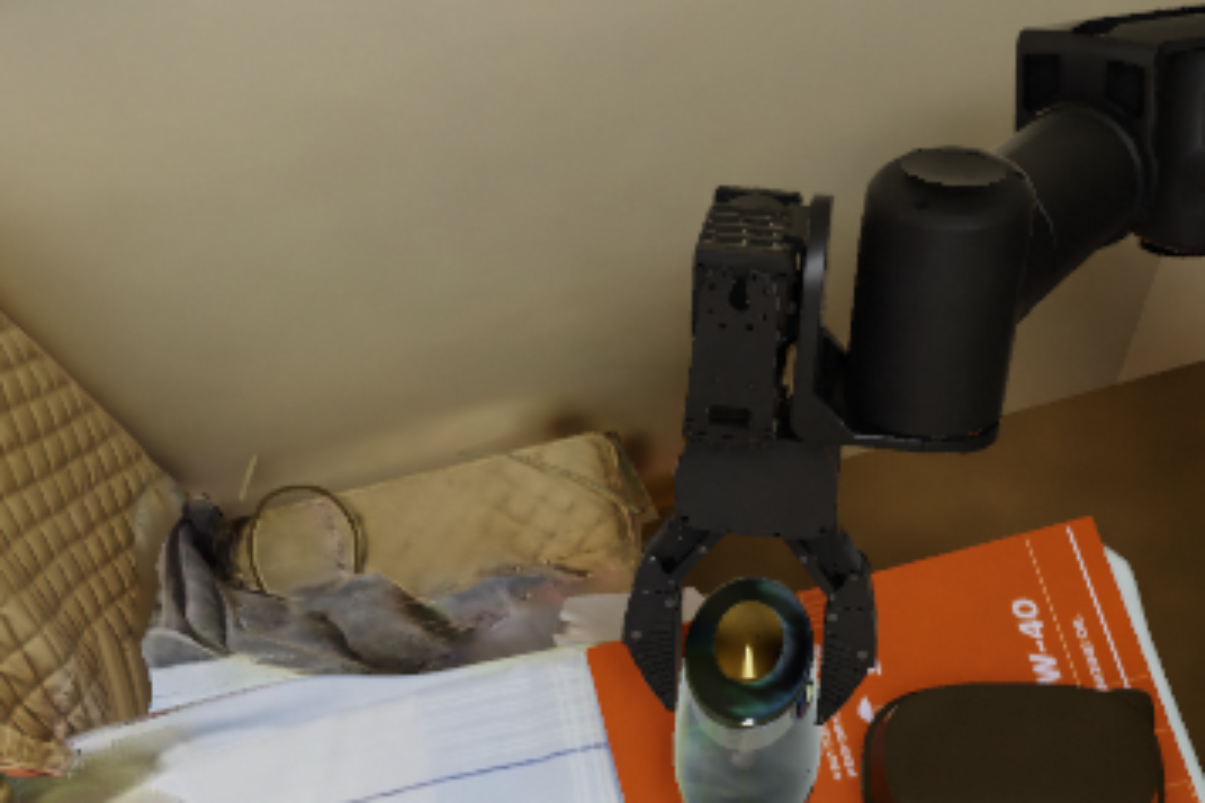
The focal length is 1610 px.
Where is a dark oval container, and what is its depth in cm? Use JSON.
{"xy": [1041, 781], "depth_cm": 100.3}
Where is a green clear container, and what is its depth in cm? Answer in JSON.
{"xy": [754, 706], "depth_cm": 82.4}
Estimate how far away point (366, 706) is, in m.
1.099
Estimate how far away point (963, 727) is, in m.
1.018
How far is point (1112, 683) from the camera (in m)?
1.087
